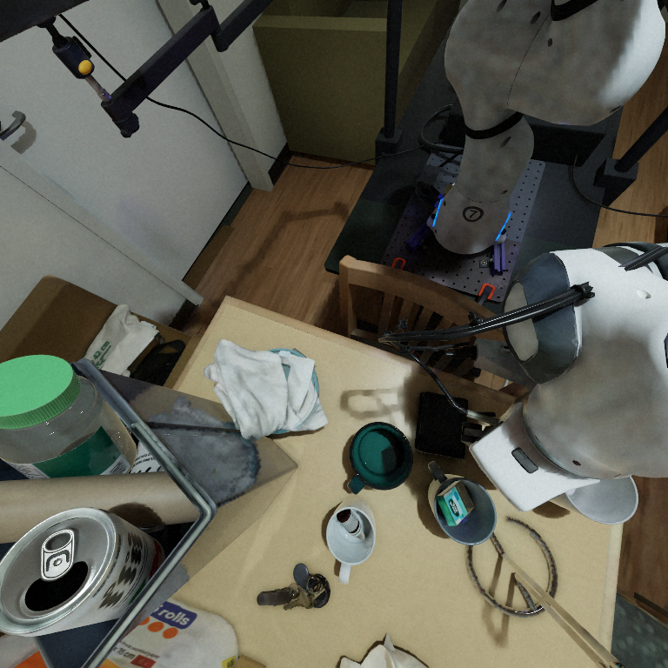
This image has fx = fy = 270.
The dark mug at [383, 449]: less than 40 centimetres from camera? No
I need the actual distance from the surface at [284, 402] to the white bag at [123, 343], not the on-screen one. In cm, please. 74.1 centimetres
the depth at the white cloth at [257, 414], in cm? 45.3 centimetres
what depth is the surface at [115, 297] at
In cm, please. 118.9 centimetres
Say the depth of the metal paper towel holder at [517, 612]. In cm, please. 41.9 centimetres
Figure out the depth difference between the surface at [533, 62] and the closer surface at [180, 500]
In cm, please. 8.4 centimetres
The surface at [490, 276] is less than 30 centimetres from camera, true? No
